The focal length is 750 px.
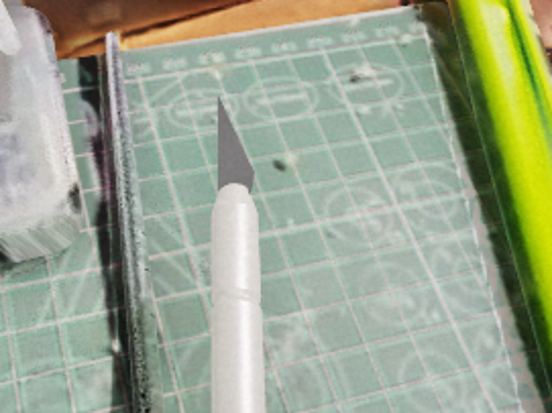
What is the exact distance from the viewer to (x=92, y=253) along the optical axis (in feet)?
0.516

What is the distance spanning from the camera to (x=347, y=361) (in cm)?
15.3

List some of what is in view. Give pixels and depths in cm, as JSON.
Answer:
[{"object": "white craft knife", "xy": [229, 277], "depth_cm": 11.8}]

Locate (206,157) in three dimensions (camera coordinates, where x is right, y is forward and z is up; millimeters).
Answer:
(-17, 174, 12)

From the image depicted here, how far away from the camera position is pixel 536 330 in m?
0.155

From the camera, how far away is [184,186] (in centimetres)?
16.9

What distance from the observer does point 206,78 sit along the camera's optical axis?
7.35 inches

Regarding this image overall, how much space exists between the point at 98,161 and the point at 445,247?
80 millimetres

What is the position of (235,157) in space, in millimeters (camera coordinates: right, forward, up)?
(-8, 135, 9)

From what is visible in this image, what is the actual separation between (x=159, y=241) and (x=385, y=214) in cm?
5.2

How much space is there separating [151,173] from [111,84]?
0.082ft

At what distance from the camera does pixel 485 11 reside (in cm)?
18.7

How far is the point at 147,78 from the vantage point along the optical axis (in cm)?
18.4

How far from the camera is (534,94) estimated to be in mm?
173
